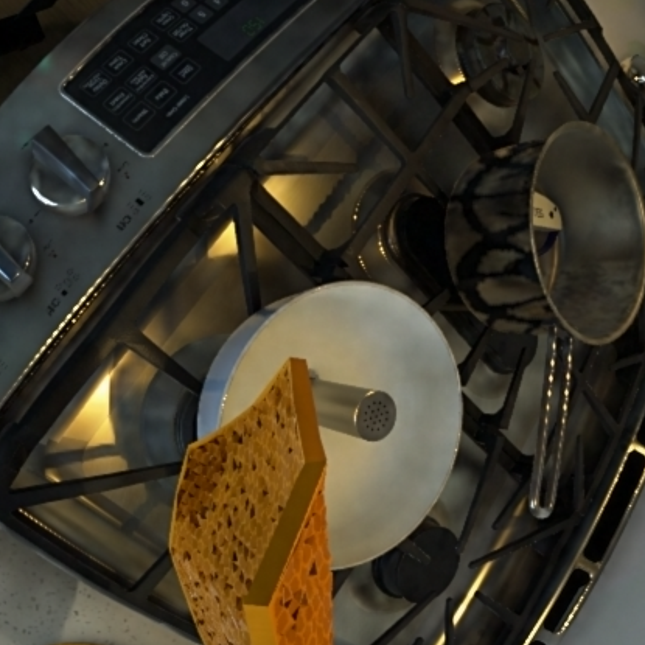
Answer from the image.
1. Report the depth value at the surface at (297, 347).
about 0.415 metres
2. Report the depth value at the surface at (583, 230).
about 0.532 metres
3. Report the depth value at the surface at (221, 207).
about 0.387 metres
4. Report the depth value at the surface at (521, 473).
about 0.567 metres
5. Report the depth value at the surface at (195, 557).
about 0.244 metres
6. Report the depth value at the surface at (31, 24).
about 1.023 metres
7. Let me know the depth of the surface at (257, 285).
about 0.402 metres
